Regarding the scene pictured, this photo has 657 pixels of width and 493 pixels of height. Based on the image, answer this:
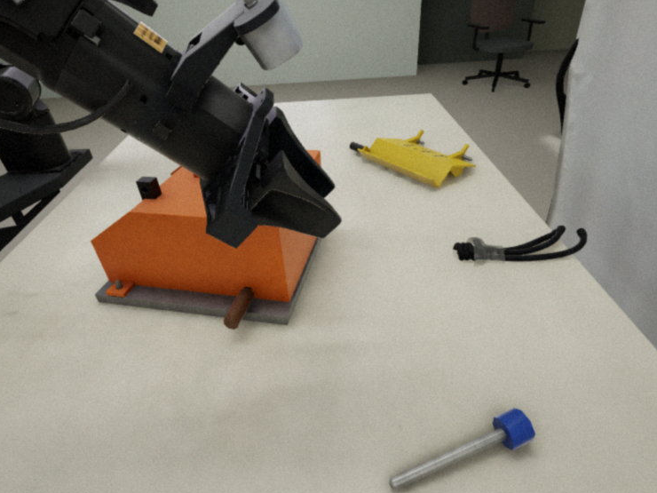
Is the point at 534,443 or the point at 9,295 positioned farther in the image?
the point at 9,295

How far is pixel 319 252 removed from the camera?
0.509 metres

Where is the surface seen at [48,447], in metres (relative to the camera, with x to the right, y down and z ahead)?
(-0.215, 0.154, 0.320)

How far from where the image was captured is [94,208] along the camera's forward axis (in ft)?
2.083

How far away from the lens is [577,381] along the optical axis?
1.119 ft

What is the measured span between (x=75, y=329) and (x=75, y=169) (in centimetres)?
41.5

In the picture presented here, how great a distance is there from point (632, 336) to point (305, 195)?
33.3cm

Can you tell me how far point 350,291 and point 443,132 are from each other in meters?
0.502

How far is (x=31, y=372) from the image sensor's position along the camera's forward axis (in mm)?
380

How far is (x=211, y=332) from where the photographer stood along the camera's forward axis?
0.409m

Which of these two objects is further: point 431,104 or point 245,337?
point 431,104

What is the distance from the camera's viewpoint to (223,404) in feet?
1.121

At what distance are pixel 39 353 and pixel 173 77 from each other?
1.079 ft

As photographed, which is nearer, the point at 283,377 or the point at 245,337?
the point at 283,377

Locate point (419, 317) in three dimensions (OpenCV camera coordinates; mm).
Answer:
(90, 70, 410)

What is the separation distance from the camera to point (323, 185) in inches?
12.71

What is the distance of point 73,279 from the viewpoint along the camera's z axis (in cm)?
49.2
